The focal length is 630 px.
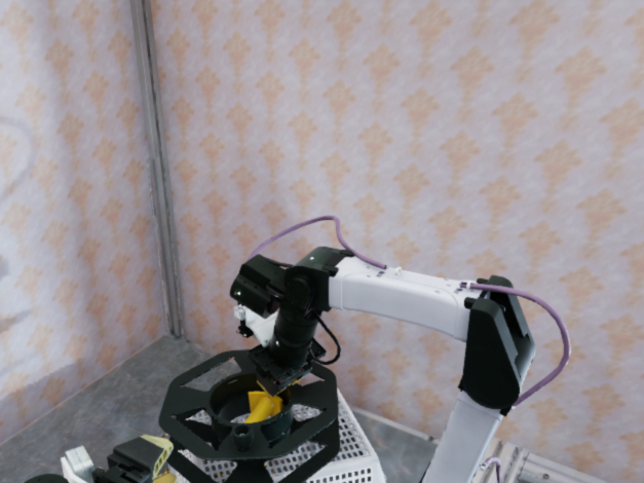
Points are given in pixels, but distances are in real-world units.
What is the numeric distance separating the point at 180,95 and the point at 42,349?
568mm

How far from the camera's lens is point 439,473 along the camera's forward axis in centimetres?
82.4

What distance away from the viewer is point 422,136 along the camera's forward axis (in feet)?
3.409

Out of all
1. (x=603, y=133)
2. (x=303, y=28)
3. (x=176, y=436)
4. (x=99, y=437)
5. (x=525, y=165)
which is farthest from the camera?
(x=99, y=437)

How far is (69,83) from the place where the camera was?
3.626 ft

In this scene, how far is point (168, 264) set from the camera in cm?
142.6

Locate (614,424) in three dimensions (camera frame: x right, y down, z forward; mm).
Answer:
(481, 303, 1064)

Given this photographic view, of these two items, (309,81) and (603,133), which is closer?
(603,133)

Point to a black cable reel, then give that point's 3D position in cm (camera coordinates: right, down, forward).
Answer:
(233, 401), at (-13.9, 25.1, 97.8)

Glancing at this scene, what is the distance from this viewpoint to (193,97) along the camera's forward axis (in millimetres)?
1245

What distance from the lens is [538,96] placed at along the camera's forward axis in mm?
938

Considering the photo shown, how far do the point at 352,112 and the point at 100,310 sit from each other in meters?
0.666

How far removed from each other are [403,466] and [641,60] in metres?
0.733

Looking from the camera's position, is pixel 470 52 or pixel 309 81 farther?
pixel 309 81

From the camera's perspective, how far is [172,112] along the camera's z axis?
1298 millimetres

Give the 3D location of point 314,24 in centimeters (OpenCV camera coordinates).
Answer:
(-1.3, -35.8, 105.8)

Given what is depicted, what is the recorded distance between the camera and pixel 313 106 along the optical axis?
3.647 feet

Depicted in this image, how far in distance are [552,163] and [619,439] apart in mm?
480
